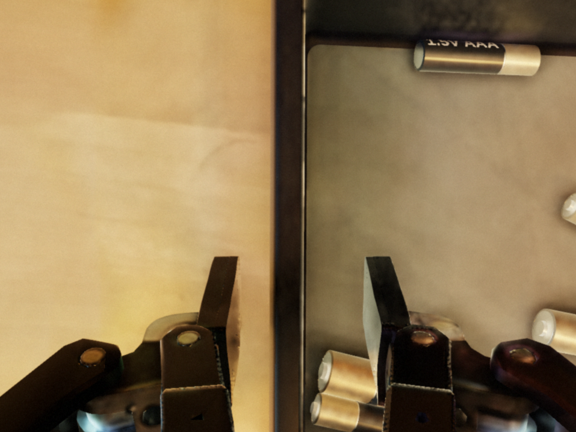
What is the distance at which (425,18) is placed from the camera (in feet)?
0.685

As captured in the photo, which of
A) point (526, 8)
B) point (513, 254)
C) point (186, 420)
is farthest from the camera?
point (513, 254)

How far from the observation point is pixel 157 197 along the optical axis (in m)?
0.213

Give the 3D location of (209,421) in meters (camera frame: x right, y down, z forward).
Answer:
(-0.013, 0.033, 0.106)

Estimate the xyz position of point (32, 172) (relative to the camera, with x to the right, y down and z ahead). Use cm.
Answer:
(-8.0, -1.3, 20.6)

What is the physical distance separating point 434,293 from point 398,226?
2.7 cm

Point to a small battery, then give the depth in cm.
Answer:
[431, 56], 21.5 cm

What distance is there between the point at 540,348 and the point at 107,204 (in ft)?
0.451

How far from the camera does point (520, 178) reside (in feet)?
0.764

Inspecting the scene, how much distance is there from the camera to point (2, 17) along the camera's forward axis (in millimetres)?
203

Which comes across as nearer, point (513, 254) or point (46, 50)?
point (46, 50)

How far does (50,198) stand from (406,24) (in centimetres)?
12.7

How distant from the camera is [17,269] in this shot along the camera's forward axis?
0.675ft

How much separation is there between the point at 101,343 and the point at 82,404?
0.046ft

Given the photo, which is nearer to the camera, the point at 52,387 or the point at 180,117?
the point at 52,387

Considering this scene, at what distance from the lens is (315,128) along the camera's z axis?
0.219 metres

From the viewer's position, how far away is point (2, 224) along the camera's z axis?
20.5 centimetres

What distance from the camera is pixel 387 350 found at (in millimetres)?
144
